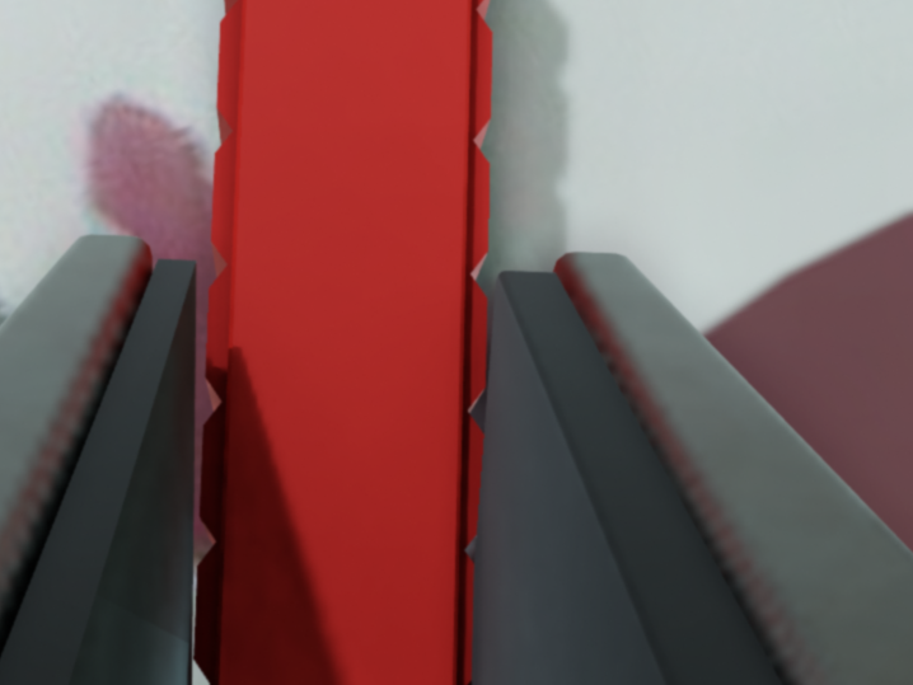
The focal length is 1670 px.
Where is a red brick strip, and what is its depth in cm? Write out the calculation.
Pixel: (315, 34)
Endpoints: (207, 384), (480, 396)
Size in pixels = √((480 - 207)² + (396 - 384)²) = 273 px
Physical size ≈ 1.6 cm
Depth = focal length · physical size / size in pixels = 1670 · 1.6 / 273 = 9.8 cm
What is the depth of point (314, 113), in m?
0.095
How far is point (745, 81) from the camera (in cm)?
12.2
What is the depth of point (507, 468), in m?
0.080
